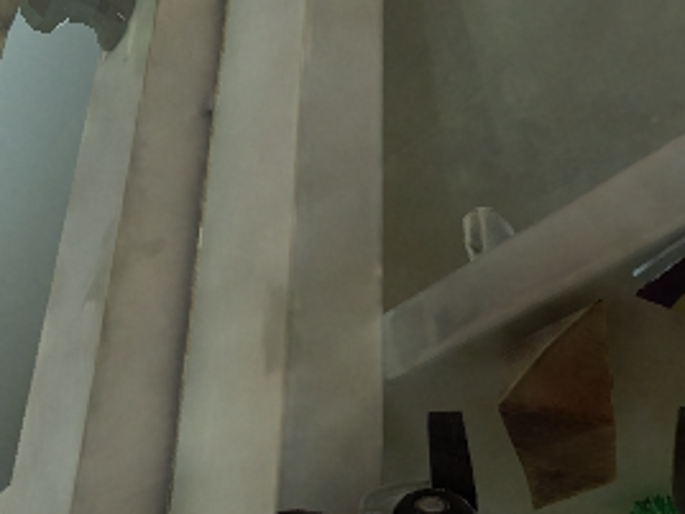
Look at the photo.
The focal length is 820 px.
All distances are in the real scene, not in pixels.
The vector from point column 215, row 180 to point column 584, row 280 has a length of 5 in.
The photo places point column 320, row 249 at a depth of 8 in.
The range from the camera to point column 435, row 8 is 18 in.
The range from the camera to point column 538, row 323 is 6 in.
